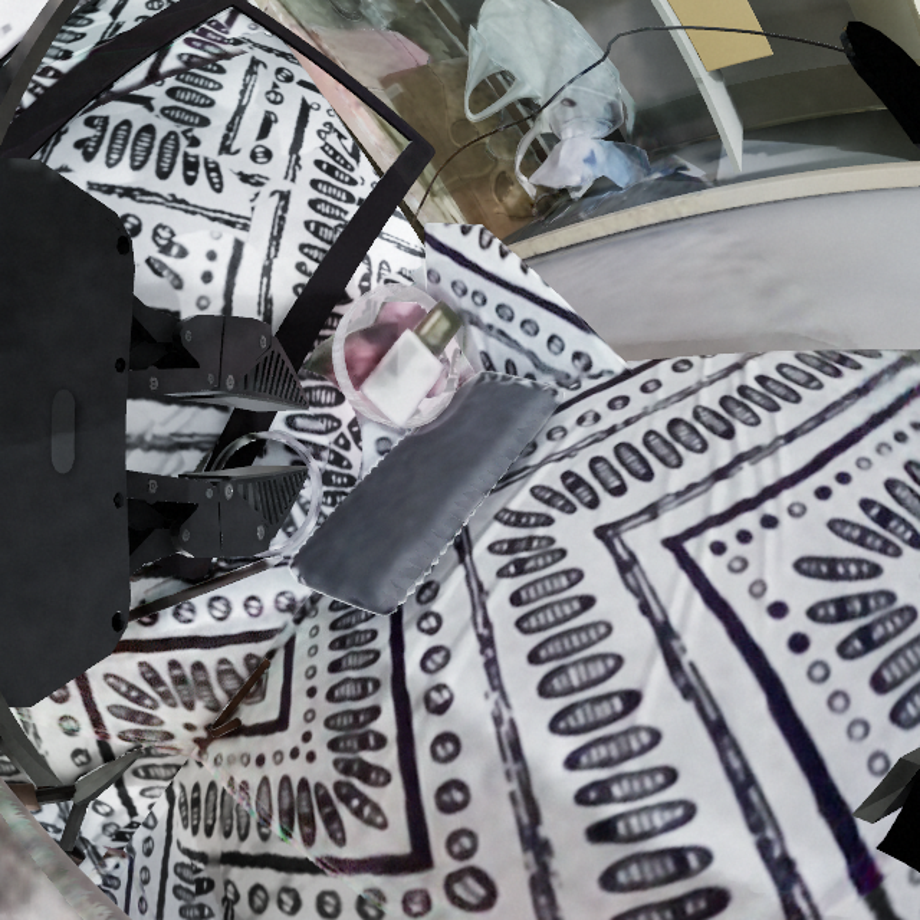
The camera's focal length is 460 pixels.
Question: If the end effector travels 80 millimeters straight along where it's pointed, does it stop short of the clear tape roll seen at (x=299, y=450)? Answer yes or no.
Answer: no

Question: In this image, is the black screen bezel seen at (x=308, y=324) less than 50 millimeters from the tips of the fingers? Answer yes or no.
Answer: no

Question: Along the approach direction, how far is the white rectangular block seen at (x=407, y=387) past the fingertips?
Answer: 69 millimeters

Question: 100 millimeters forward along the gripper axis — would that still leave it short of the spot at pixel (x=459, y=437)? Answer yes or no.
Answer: no

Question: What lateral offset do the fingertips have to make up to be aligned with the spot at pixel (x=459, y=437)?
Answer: right 79 millimeters

